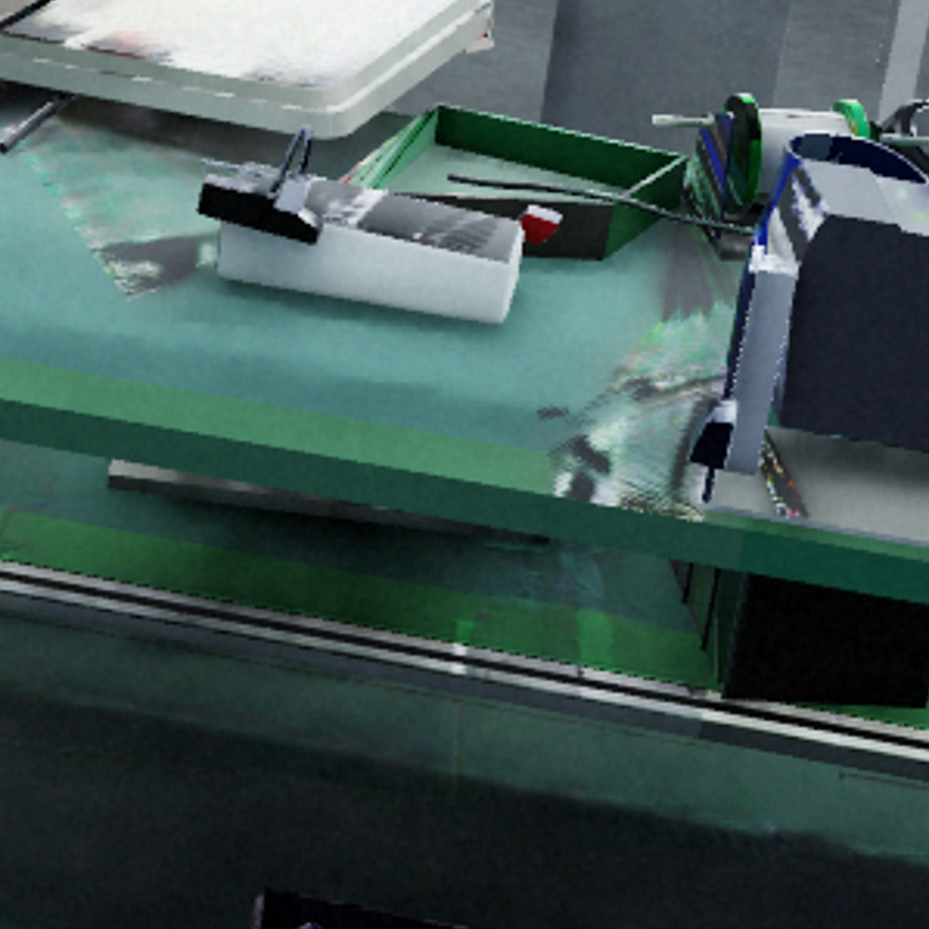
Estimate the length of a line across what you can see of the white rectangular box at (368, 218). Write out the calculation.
Real size ≈ 16.3 cm
Edge pixels: (202, 190), (521, 245)
Apparent size = √((521 - 202)² + (245 - 190)²) = 324 px
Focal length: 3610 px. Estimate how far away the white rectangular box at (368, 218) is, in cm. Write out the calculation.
Depth = focal length · real size / apparent size = 3610 · 16.3 / 324 = 181.6 cm
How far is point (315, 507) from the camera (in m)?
2.38
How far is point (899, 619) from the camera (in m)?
2.18
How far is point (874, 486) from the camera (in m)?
1.66
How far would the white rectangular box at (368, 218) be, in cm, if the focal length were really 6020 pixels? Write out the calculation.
Depth = focal length · real size / apparent size = 6020 · 16.3 / 324 = 302.9 cm
